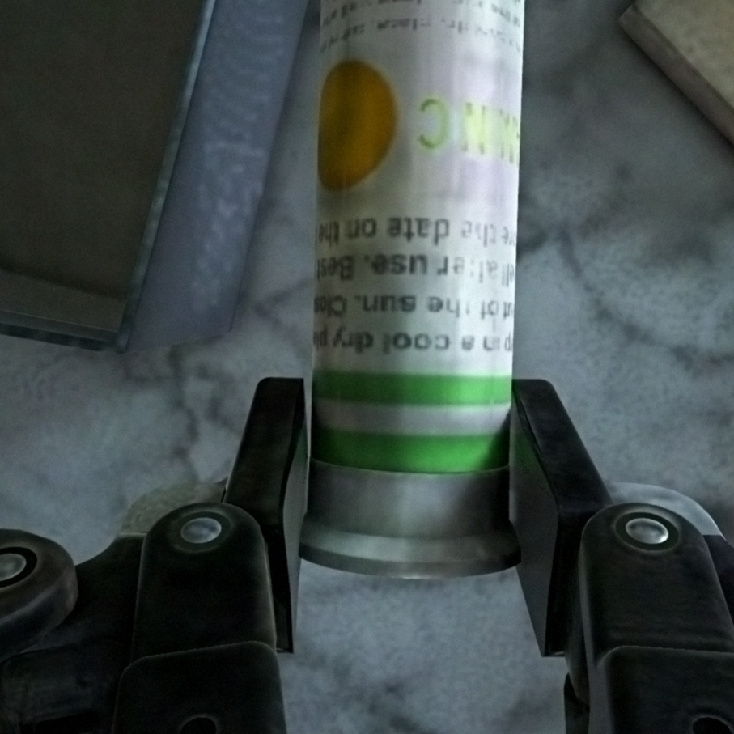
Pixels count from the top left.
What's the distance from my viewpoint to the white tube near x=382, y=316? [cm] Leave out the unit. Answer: 10.8
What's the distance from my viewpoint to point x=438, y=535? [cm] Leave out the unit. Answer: 10.8
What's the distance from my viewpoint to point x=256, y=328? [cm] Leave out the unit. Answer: 25.7
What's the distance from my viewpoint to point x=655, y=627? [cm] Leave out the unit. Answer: 7.2
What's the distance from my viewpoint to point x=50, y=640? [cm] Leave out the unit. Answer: 8.0
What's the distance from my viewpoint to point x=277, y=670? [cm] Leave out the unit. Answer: 6.3
